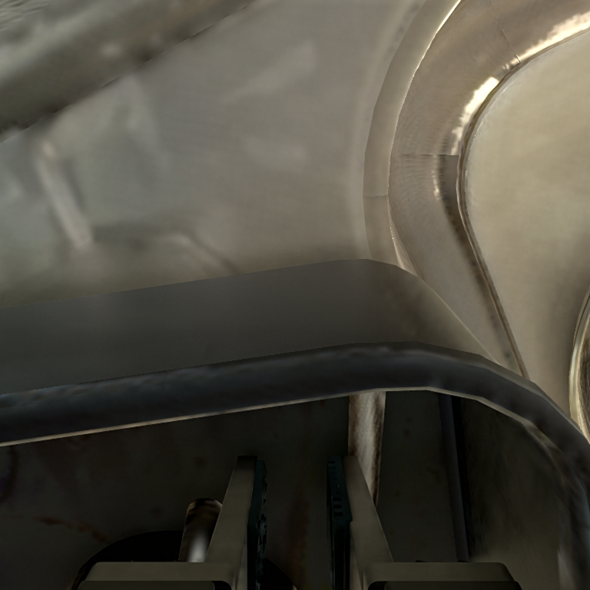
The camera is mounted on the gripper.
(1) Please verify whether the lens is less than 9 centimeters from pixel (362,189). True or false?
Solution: False
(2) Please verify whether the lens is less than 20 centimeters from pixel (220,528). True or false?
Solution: True
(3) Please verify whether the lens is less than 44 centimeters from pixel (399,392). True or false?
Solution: True
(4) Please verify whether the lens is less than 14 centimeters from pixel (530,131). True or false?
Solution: False
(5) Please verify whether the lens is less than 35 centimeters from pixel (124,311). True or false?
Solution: True
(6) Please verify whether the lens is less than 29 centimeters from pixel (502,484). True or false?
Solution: True
